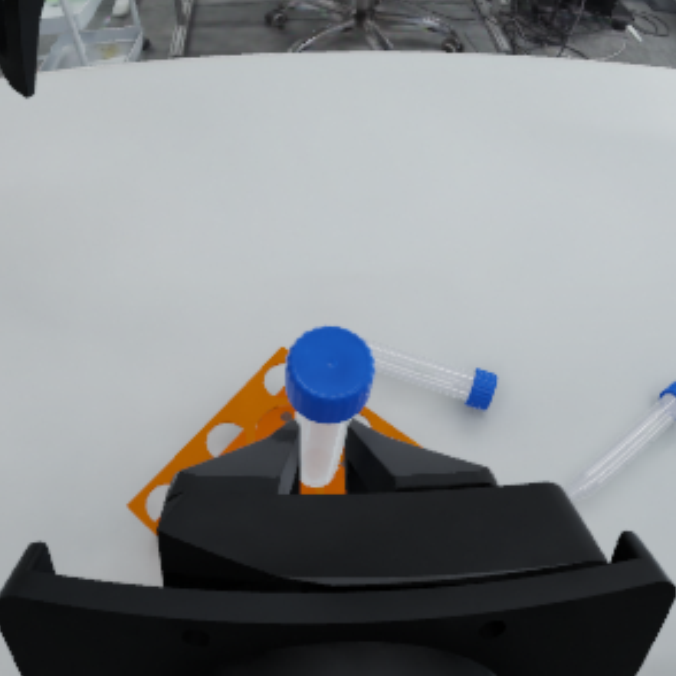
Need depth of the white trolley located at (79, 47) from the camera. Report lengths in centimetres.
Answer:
115.1 cm
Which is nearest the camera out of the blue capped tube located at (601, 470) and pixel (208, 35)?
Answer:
the blue capped tube located at (601, 470)
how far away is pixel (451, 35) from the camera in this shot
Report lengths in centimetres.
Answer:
163.6 cm
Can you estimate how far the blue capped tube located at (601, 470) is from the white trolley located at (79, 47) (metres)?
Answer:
1.345 m
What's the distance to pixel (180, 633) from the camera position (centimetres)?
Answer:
7.2 cm
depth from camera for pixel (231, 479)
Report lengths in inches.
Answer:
3.9 in
